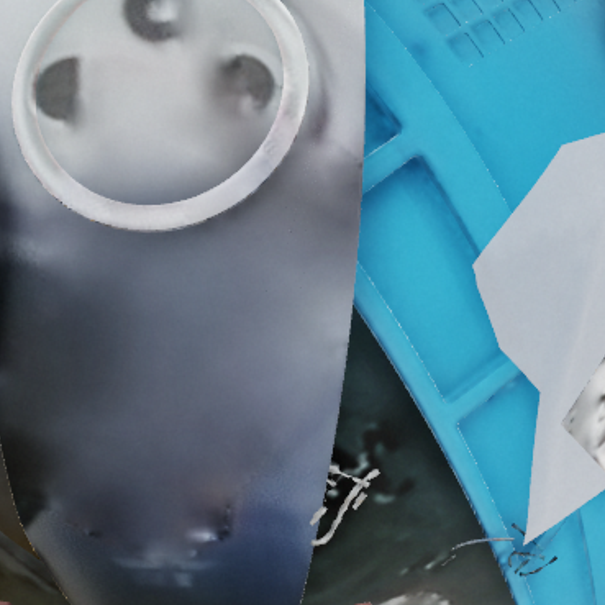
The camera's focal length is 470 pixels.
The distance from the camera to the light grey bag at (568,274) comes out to 10.2 cm.
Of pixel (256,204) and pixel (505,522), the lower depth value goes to pixel (256,204).
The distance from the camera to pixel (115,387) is 8.8 cm.
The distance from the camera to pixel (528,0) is 9.4 cm.
